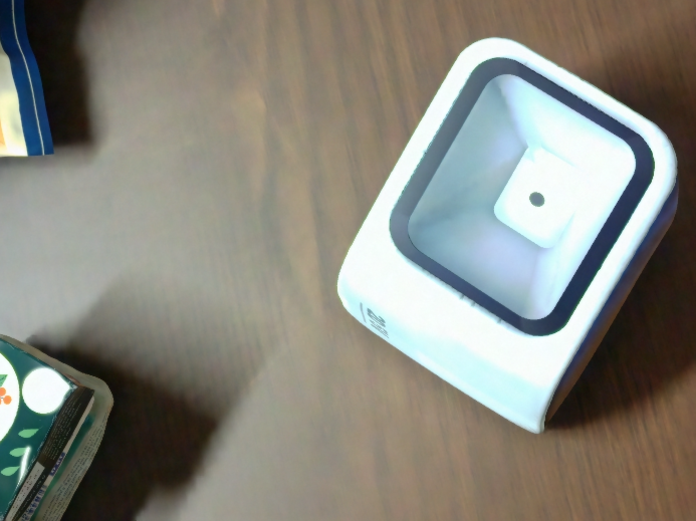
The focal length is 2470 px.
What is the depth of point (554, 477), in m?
0.909
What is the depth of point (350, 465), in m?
0.922
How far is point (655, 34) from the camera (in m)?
0.934
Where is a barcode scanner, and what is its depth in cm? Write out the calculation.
Pixel: (508, 290)
Endpoints: (397, 161), (626, 297)
Size in pixels = sqrt((626 - 397)**2 + (297 - 161)**2) = 266 px
Physical size ~ 9.3 cm
Depth = focal length * physical size / size in pixels = 2470 * 9.3 / 266 = 86.4 cm
